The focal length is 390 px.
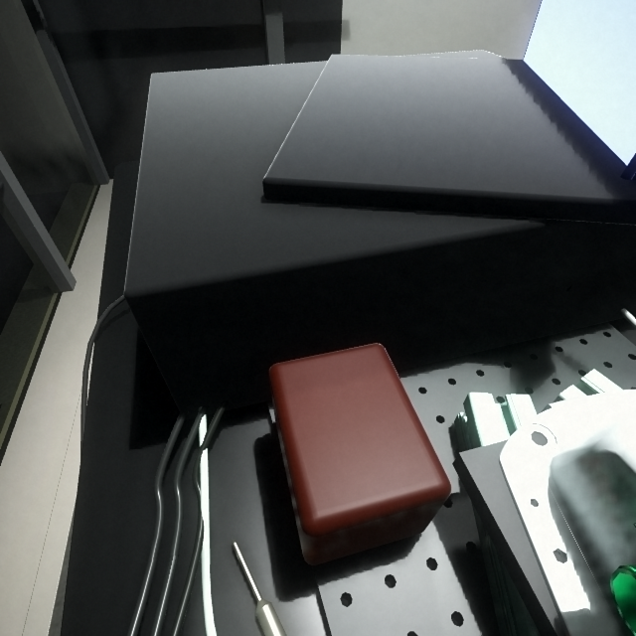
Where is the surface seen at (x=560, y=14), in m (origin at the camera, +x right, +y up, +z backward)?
(0.234, 0.292, -0.371)

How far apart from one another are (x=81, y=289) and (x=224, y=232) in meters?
1.563

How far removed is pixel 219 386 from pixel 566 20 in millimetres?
448

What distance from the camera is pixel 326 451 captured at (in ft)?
0.616

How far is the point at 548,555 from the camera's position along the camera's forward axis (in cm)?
16.8

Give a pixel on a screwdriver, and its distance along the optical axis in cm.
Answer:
(263, 607), 20.0 cm

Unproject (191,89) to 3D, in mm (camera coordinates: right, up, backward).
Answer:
(-142, 255, -432)

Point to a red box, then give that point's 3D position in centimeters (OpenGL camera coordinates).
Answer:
(330,454), at (0.6, -6.6, -18.7)

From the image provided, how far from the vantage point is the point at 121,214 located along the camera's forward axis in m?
0.480

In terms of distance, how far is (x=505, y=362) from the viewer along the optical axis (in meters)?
0.310

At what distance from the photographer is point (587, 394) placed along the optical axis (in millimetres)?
257

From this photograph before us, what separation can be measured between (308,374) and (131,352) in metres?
0.189

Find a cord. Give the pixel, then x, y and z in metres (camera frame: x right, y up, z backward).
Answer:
(199, 543), at (-0.069, -0.131, -0.224)

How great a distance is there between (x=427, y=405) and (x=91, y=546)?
0.232 metres

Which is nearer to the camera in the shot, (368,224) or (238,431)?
(368,224)

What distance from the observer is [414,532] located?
8.37 inches

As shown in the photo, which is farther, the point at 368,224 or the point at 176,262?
the point at 368,224

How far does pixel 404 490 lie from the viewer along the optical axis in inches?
6.90

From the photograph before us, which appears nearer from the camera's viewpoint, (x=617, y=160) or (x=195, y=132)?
(x=617, y=160)

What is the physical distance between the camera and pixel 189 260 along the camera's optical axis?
0.675 feet
